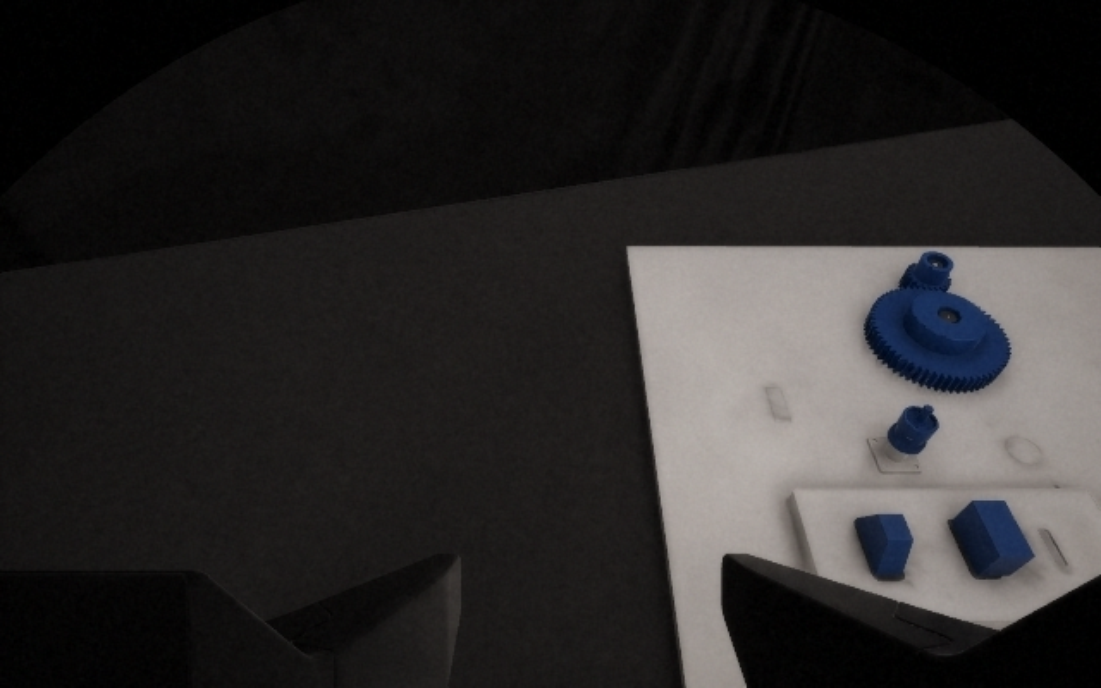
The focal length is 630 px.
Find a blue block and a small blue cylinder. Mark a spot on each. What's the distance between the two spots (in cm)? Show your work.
Blue block: pixel (888, 558), depth ≈ 22.0 cm
Small blue cylinder: pixel (907, 441), depth ≈ 25.2 cm
Difference in the image plane ≈ 4.3 cm
Depth difference = 25.2 - 22.0 = 3.2 cm
Distance = √(difference in the image plane² + depth difference²) = √(4.3² + 3.2²) = 5.4 cm
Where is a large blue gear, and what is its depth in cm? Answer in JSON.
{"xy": [952, 367], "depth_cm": 28.9}
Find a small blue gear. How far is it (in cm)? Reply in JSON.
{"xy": [938, 277], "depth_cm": 32.2}
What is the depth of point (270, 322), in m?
0.33
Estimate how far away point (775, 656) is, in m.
0.09
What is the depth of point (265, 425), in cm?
28.5
